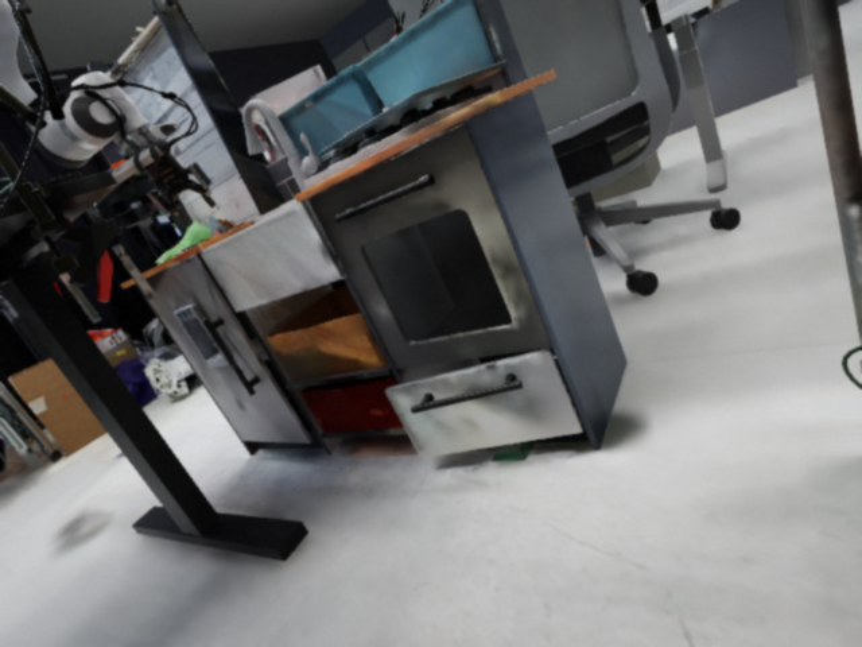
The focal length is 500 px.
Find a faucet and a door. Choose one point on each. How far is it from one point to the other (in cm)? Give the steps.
Faucet: at (251, 132), depth: about 110.0 cm
Door: at (468, 268), depth: about 79.2 cm
Difference across the image: about 56.4 cm
Depth difference = 110.0 - 79.2 = 30.8 cm
Distance = sqrt(difference across the image^2 + depth difference^2) = sqrt(56.4^2 + 30.8^2) = 64.3 cm
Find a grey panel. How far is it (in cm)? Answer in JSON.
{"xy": [497, 398], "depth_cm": 84.9}
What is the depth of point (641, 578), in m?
0.601
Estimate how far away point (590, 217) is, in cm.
149.7
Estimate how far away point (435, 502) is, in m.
0.897
